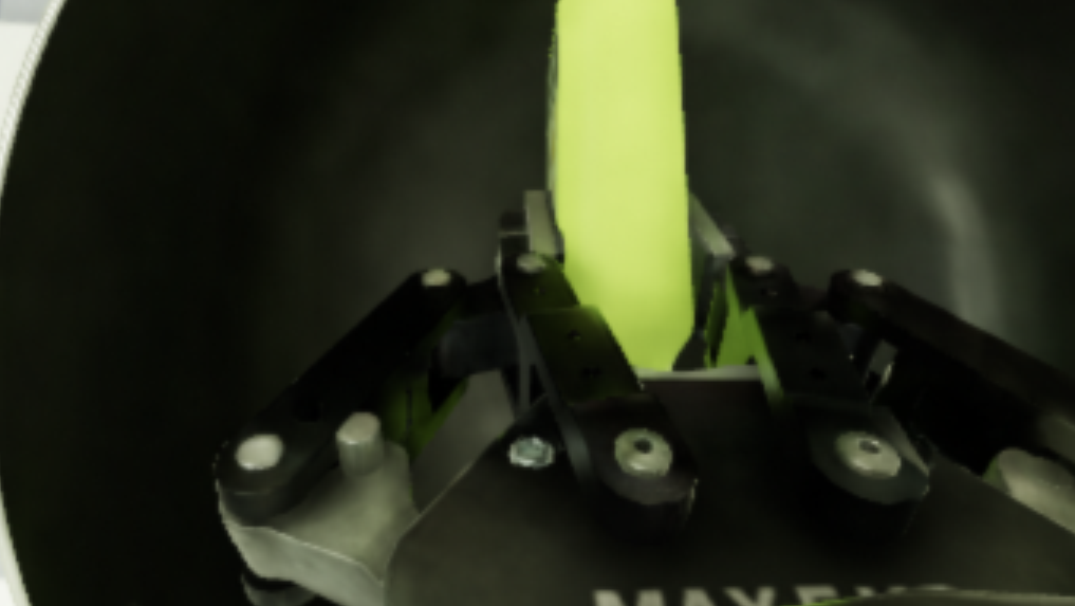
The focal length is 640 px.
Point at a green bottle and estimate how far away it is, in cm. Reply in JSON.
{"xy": [619, 264], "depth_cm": 13.4}
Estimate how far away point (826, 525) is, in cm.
7.3
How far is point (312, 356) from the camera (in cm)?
19.2
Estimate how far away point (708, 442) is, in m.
0.087
